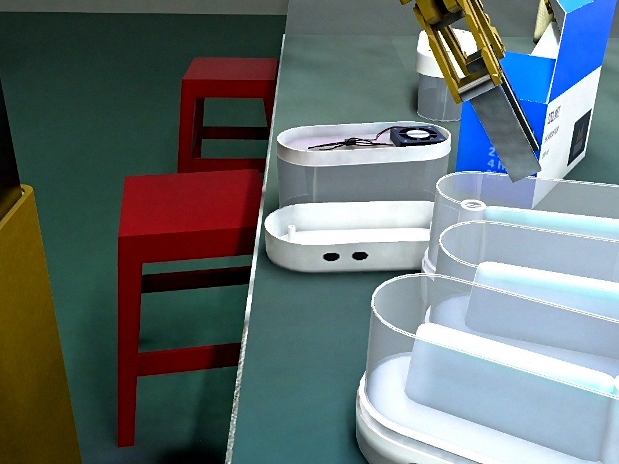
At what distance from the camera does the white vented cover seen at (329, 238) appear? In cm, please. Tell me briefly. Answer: I'd say 67.4 cm.
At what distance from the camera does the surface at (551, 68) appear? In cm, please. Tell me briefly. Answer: I'd say 69.0 cm.
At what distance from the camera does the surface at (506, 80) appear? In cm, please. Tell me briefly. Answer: I'd say 52.9 cm.
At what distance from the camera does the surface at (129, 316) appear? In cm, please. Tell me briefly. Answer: I'd say 139.2 cm.
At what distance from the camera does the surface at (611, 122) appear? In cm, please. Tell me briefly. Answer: I'd say 99.2 cm.
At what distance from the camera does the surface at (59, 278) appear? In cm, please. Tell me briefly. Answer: I'd say 208.5 cm.
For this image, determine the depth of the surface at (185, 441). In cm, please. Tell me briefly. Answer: I'd estimate 150.2 cm.
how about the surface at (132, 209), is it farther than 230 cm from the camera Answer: No.
